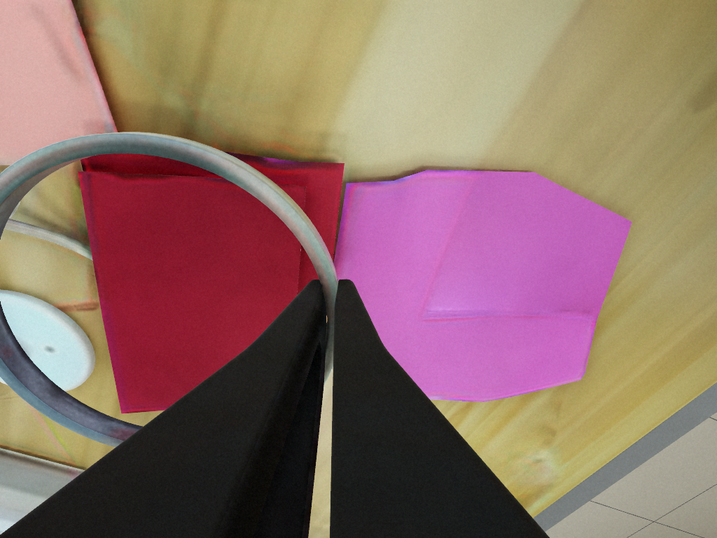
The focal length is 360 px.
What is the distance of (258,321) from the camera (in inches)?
6.27

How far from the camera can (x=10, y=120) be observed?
0.123 metres

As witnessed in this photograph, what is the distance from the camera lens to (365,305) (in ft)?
0.532

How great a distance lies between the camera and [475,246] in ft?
0.487

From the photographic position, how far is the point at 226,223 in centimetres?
13.4

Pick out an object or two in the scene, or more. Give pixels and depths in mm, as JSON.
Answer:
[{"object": "thin ring", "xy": [185, 151], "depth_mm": 69}]

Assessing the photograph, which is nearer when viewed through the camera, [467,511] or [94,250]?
[467,511]

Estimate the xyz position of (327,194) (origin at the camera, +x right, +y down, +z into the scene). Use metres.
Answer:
(-0.012, -0.028, 0.134)

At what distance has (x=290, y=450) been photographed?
7.1 cm

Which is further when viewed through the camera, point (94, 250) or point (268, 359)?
point (94, 250)

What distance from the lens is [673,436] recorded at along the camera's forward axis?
214 mm

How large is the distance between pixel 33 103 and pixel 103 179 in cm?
3.2

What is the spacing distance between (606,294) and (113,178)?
203 millimetres

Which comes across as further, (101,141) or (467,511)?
(101,141)

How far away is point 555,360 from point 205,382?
17.6 cm

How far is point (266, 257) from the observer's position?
0.143 m

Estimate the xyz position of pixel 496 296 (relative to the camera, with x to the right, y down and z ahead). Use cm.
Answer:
(6.1, 1.2, 16.0)
